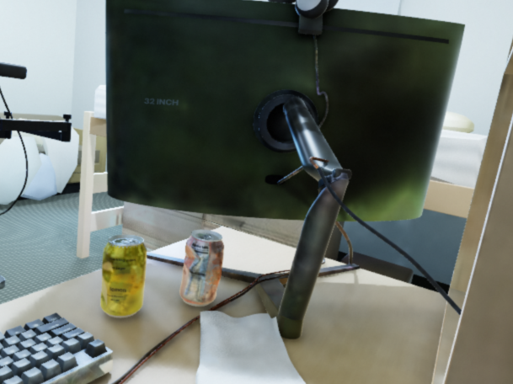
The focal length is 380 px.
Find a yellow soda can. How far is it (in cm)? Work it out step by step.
Position in the image: (123, 287)
Edge pixels: (120, 317), (126, 235)
Size in the image = sqrt((126 - 120)^2 + (317 - 235)^2) = 82 px
Real size: about 12.5 cm
Distance from the camera = focal length * real size / size in the image = 380 * 12.5 / 82 = 57.9 cm
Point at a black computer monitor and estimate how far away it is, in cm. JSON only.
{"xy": [226, 94], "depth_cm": 70.1}
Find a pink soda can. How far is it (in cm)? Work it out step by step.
Position in the image: (202, 292)
Edge pixels: (197, 306), (207, 230)
Size in the image = sqrt((207 - 197)^2 + (306 - 230)^2) = 77 px
Real size: about 13.1 cm
Distance from the camera = focal length * real size / size in the image = 380 * 13.1 / 77 = 64.6 cm
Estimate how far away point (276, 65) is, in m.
0.695
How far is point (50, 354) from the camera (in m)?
0.439
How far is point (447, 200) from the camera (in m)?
1.374
